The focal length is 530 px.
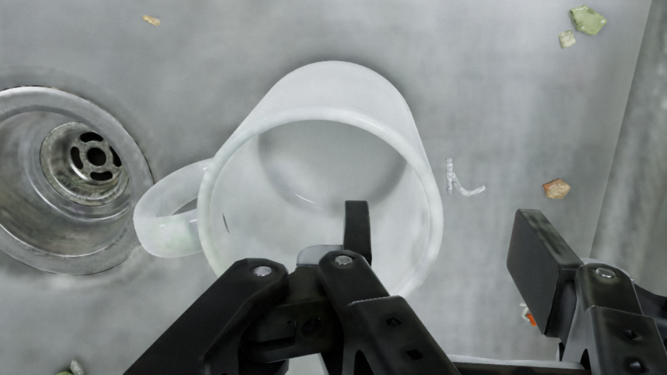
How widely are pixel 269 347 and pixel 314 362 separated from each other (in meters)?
0.218

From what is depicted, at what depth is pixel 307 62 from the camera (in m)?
0.260

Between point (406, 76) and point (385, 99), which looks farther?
point (406, 76)

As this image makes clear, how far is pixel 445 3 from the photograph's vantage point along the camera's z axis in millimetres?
246

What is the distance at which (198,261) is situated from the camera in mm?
305

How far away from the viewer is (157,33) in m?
0.258

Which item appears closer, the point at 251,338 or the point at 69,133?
the point at 251,338

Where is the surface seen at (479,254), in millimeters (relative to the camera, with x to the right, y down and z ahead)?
(81, 37, 293)

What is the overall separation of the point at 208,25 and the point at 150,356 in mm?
198

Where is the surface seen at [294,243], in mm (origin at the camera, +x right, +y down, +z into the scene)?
(-18, 26, 241)

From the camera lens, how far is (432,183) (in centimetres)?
17.0

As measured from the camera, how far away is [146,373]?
8.7 centimetres

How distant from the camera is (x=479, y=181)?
0.278 meters

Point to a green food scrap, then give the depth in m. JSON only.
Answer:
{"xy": [587, 23], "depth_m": 0.243}

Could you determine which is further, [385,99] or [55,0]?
[55,0]

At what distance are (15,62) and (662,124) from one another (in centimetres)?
31.9

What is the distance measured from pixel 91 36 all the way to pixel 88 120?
44mm

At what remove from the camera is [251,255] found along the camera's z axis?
21.1 cm
